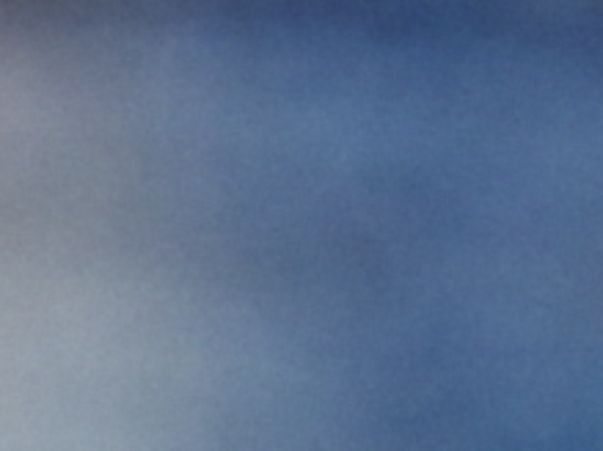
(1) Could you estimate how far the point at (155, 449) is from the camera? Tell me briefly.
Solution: Somewhere near 45.4 cm.
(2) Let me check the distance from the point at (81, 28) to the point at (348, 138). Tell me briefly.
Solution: Around 3.9 cm.
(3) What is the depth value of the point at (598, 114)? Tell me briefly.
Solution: 46.6 cm.
